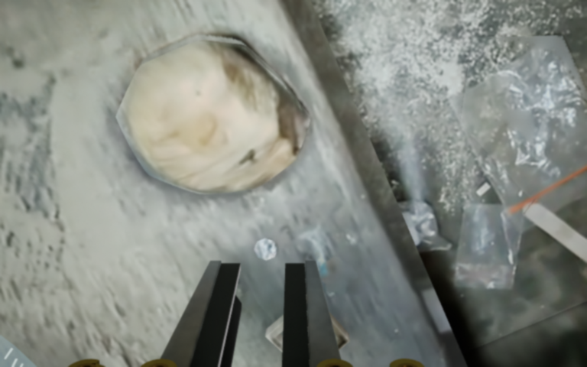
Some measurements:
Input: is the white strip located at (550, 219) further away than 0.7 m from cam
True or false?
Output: false
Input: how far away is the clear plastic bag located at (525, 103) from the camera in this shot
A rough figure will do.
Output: approximately 0.32 m
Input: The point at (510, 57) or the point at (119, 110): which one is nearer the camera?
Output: the point at (119, 110)
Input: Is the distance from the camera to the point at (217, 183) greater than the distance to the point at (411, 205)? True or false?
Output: false
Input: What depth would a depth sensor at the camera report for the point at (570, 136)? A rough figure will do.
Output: approximately 0.33 m
